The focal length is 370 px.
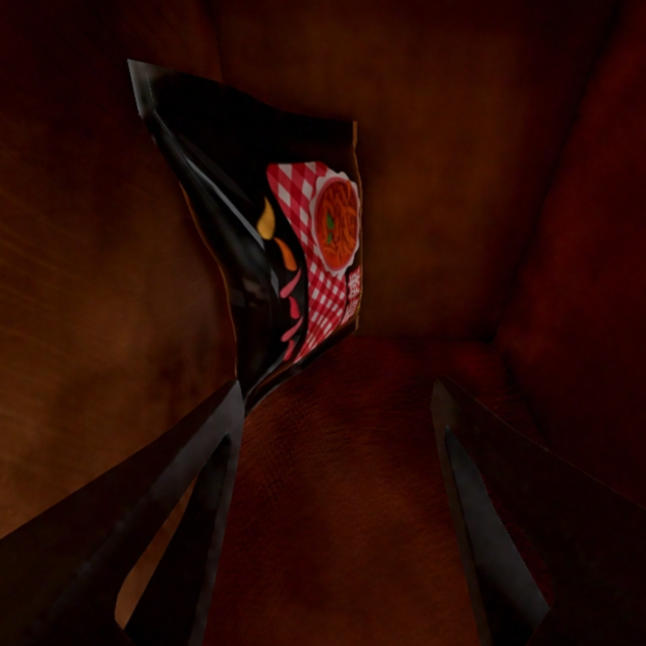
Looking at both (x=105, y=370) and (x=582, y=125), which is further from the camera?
(x=582, y=125)

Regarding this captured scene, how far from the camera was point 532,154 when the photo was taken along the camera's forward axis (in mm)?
221

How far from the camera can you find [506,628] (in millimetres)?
78

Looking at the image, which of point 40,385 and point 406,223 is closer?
point 40,385

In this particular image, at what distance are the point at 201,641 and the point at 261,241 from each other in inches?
5.25

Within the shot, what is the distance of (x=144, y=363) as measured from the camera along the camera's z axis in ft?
0.50

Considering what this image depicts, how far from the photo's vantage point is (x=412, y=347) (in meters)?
0.31

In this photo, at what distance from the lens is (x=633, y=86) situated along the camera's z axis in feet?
0.53

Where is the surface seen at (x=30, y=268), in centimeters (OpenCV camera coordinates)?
(-7.4, -1.4, 10.0)

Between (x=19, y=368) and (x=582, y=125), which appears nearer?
(x=19, y=368)

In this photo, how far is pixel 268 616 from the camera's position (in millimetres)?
174

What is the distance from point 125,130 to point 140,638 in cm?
14.5

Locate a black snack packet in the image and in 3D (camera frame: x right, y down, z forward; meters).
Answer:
[266, 167], at (-0.024, -0.070, 0.163)

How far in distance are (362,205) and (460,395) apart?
187 millimetres

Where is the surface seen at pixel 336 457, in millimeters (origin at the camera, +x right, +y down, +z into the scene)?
(10, 83, 235)

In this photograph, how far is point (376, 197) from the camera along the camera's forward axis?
24.6 centimetres

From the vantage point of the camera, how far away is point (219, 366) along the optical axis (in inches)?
9.66

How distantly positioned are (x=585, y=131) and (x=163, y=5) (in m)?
0.22
